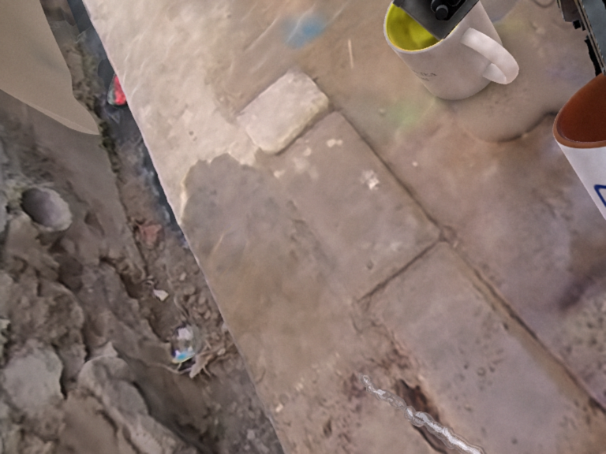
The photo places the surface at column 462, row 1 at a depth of 204 millimetres.
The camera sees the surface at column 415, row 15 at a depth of 223 millimetres.
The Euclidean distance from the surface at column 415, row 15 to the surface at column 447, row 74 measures 269 millimetres.
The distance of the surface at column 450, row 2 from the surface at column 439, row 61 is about 265 millimetres.
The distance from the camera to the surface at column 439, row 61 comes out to 454 millimetres.
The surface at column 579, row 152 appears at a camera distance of 233 millimetres.
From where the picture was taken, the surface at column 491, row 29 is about 469 millimetres away.
